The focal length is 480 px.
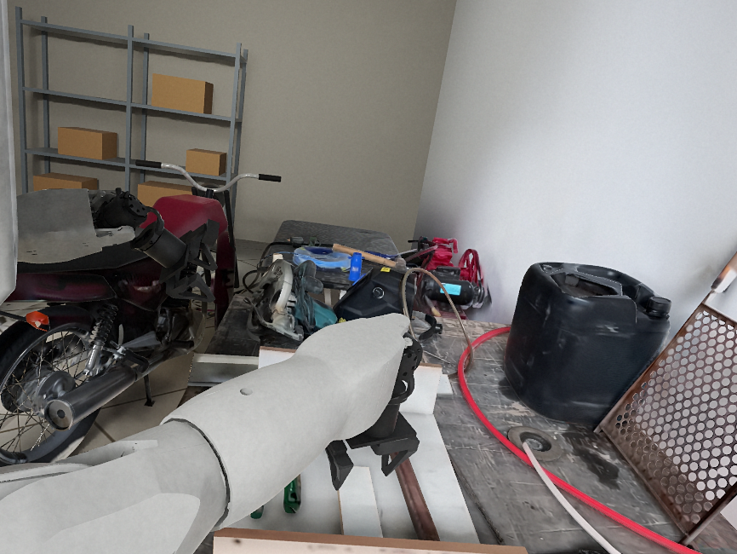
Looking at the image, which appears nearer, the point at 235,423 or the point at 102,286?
the point at 235,423

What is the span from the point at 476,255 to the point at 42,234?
2040 millimetres

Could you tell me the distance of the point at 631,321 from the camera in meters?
1.115

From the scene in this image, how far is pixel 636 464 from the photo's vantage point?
1058 mm

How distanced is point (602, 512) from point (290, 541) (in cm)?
64.1

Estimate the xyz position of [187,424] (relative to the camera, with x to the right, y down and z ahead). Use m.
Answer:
(-0.141, 0.114, 0.373)

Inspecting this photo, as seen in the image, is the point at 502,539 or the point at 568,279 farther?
the point at 568,279

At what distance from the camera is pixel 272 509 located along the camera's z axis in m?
0.791

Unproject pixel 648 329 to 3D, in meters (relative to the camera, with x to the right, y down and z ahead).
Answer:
(0.634, 0.118, 1.124)

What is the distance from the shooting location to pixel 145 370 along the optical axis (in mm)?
1884

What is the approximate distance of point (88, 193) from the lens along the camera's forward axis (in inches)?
31.18

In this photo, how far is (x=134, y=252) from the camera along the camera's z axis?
1817 millimetres

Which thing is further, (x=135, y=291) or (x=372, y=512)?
(x=135, y=291)

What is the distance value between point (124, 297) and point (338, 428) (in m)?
1.624

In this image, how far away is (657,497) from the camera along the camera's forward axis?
38.29 inches

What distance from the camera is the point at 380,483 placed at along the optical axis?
0.888 m

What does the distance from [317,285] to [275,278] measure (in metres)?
0.127

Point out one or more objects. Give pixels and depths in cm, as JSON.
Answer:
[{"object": "red hose", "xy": [662, 542], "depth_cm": 88.2}, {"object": "white hose", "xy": [555, 491], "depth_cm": 93.3}, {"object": "rusty barbecue grill", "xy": [683, 522], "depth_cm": 91.2}, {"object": "black jerrycan", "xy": [551, 343], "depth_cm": 115.9}]
